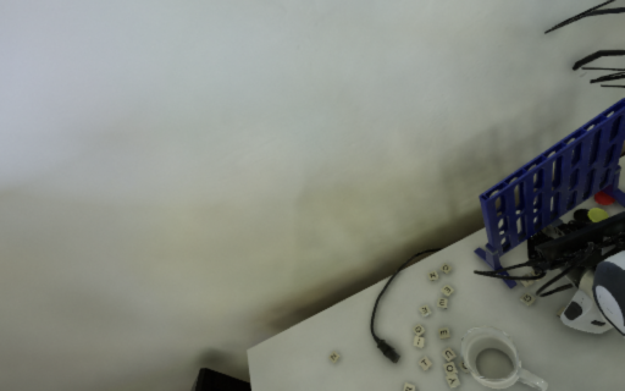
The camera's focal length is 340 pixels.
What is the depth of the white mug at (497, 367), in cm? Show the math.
Actual size ≈ 8.0 cm
Endpoints: (479, 382), (518, 351)
Size in pixels = √((518 − 479)² + (382 − 351)²) = 50 px
Distance = focal length × actual size ÷ size in pixels = 340 × 8.0 ÷ 50 = 54.4 cm
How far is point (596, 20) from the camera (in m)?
0.529
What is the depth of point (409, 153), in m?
0.637
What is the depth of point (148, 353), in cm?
94.6
